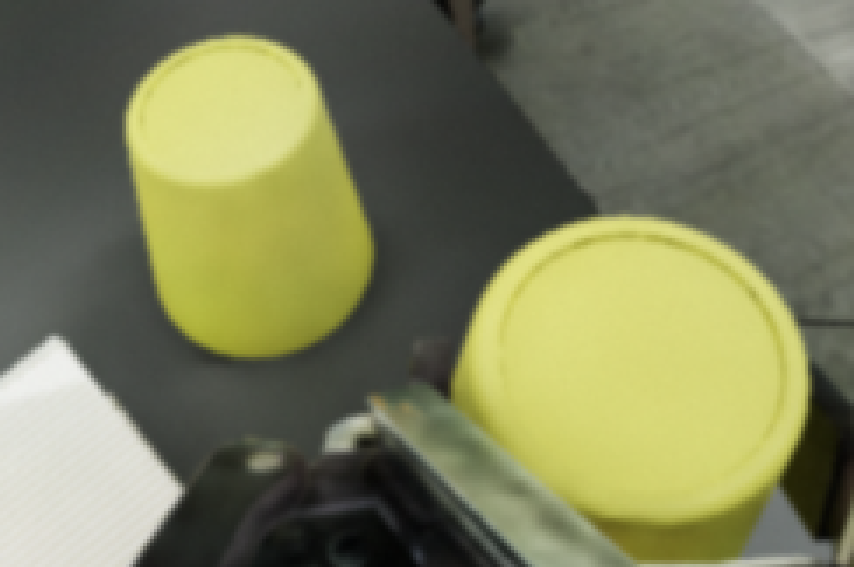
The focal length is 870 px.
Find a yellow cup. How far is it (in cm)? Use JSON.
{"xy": [257, 127], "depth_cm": 22.9}
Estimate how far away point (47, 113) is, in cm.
33.5
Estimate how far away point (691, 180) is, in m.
1.25
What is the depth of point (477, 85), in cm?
34.9
